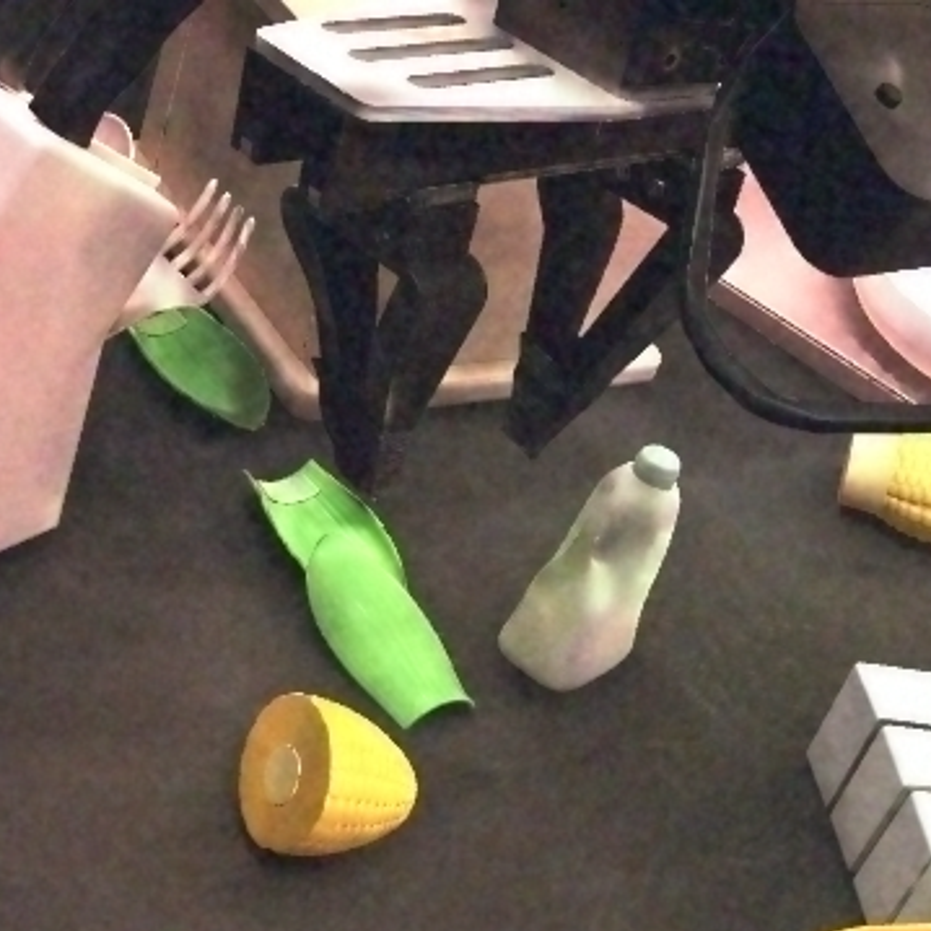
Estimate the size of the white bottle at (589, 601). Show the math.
Physical size: about 7.1 cm
Edges: (537, 681), (679, 468)
Size in pixels = sqrt((679 - 537)^2 + (681 - 468)^2) = 256 px
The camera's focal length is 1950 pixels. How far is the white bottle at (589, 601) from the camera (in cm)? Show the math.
Distance = focal length * physical size / size in pixels = 1950 * 7.1 / 256 = 54.1 cm
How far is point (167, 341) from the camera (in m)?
0.62
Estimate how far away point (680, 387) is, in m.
0.69
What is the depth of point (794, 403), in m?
0.32
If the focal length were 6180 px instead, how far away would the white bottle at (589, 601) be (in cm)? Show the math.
Distance = focal length * physical size / size in pixels = 6180 * 7.1 / 256 = 171.4 cm
